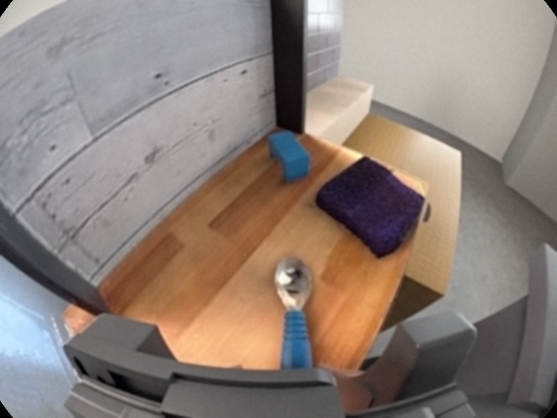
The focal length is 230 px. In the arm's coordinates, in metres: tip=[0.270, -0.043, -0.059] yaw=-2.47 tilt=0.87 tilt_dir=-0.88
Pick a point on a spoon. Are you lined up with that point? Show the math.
Spoon: pixel (289, 284)
Spot straight below the gripper: (280, 370)
Error right in the image ≈ 0.007 m
Error up in the image ≈ 0.072 m
Image right, in the arm's axes = (cos(yaw), sin(yaw)) = (cos(-2.47), sin(-2.47)) = (-0.783, -0.622)
Image up, in the arm's axes = (-sin(yaw), cos(yaw)) = (0.622, -0.783)
Move = error right × image right + error up × image up = 0.007 × (-0.783, -0.622) + 0.072 × (0.622, -0.783) = (0.039, -0.061) m
Target = tip + move = (0.270, -0.043) + (0.039, -0.061) = (0.309, -0.104) m
Length of the move = √(0.039² + (-0.061)²) = 0.072 m
Lined up (within 0.02 m)? 0.072 ≥ 0.02, so no
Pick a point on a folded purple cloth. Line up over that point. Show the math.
Folded purple cloth: pixel (376, 198)
Spot straight below the gripper: (280, 370)
Error right in the image ≈ 0.106 m
Error up in the image ≈ 0.160 m
Image right, in the arm's axes = (cos(yaw), sin(yaw)) = (cos(-2.47), sin(-2.47)) = (-0.783, -0.622)
Image up, in the arm's axes = (-sin(yaw), cos(yaw)) = (0.622, -0.783)
Move = error right × image right + error up × image up = 0.106 × (-0.783, -0.622) + 0.160 × (0.622, -0.783) = (0.017, -0.191) m
Target = tip + move = (0.270, -0.043) + (0.017, -0.191) = (0.287, -0.234) m
Length of the move = √(0.017² + (-0.191)²) = 0.192 m
Already lined up (within 0.02 m)? 0.192 ≥ 0.02, so no
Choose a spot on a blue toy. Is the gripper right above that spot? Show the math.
Blue toy: pixel (291, 165)
Spot straight below the gripper: (280, 370)
Error right in the image ≈ 0.014 m
Error up in the image ≈ 0.199 m
Image right, in the arm's axes = (cos(yaw), sin(yaw)) = (cos(-2.47), sin(-2.47)) = (-0.783, -0.622)
Image up, in the arm's axes = (-sin(yaw), cos(yaw)) = (0.622, -0.783)
Move = error right × image right + error up × image up = 0.014 × (-0.783, -0.622) + 0.199 × (0.622, -0.783) = (0.113, -0.165) m
Target = tip + move = (0.270, -0.043) + (0.113, -0.165) = (0.383, -0.208) m
Length of the move = √(0.113² + (-0.165)²) = 0.200 m
Lined up (within 0.02 m)? 0.200 ≥ 0.02, so no
